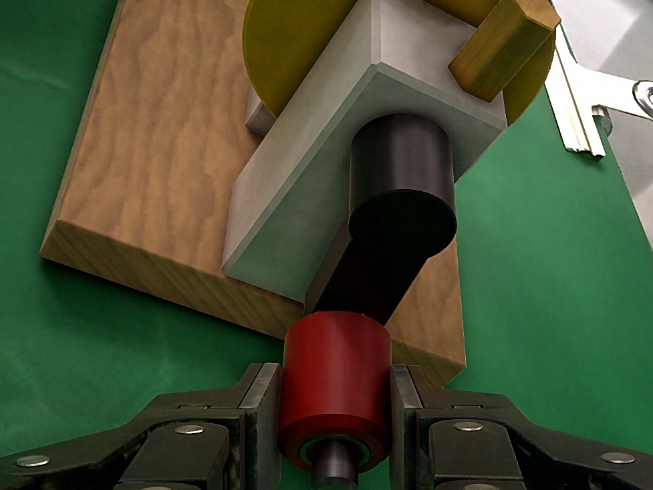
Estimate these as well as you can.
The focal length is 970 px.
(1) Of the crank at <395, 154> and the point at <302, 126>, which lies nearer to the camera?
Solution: The crank at <395, 154>
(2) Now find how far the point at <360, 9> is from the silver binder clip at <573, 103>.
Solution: 18.9 cm
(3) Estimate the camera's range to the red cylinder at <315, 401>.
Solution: 16.2 cm
